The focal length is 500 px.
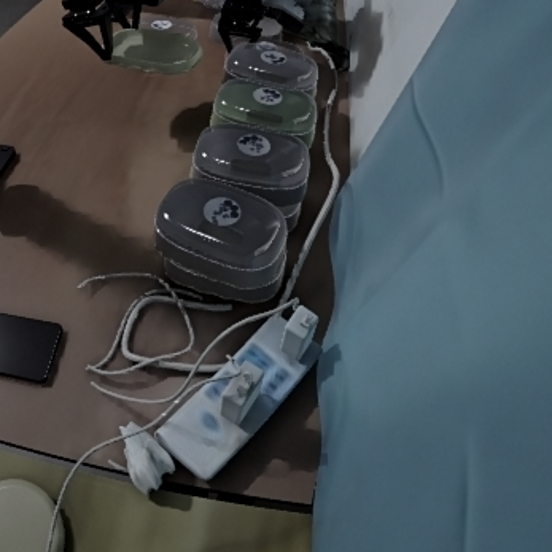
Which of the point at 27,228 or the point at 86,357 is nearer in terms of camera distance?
the point at 86,357

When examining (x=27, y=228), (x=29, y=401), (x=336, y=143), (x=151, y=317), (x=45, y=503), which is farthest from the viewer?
(x=336, y=143)

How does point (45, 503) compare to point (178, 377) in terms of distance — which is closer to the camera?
point (45, 503)

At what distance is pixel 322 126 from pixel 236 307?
0.36 metres

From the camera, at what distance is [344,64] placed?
87.6cm

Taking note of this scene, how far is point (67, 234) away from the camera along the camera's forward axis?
0.58m

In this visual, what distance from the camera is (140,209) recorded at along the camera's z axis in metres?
0.61

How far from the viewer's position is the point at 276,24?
0.90 meters

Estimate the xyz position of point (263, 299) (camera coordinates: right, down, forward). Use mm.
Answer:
(-14, 27, 562)

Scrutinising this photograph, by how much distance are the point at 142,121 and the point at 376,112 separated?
1.136 ft

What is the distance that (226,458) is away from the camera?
1.403ft

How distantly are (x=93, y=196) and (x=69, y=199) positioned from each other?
3.2 centimetres

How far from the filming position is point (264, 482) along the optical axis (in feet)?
1.47

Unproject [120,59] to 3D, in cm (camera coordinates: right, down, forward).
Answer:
(-20.0, -29.2, 59.8)

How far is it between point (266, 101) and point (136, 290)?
29.3 cm

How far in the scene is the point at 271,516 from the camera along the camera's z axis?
0.43 metres

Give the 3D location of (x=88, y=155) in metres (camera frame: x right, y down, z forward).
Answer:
(-0.264, -0.176, 0.660)

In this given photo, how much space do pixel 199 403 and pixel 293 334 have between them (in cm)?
11.0

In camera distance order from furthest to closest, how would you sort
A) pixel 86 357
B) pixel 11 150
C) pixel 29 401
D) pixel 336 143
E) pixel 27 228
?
pixel 336 143, pixel 11 150, pixel 27 228, pixel 86 357, pixel 29 401

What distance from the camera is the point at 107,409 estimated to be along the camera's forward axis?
1.520 feet

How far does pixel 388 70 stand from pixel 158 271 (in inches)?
16.30

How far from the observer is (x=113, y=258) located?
0.57 metres

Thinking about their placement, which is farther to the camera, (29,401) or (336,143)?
(336,143)
